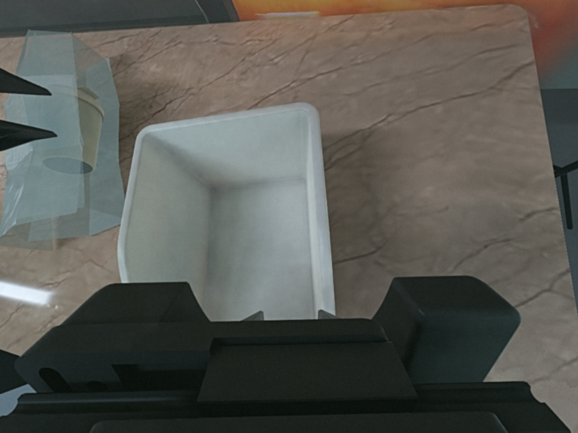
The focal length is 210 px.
1. What's the distance to the spot at pixel <5, 292> from the camera position?
[A] 0.38 metres
[B] 0.20 metres
[C] 0.11 metres
[D] 0.06 metres
A
2. How far is the spot at pixel <115, 260> from where the picture was taken?
[A] 0.05 metres
[B] 0.18 metres
[C] 0.09 metres
[D] 0.36 metres
D
3. Distance from camera to the spot at pixel <322, 59>: does it exceed 0.2 metres?
[A] No
[B] Yes
B
4. please estimate depth for the spot at pixel <279, 182>
[A] 0.17 metres
[B] 0.09 metres
[C] 0.34 metres
C
5. In this picture, how far from the camera is the spot at pixel <278, 66>?
[A] 0.41 metres
[B] 0.21 metres
A
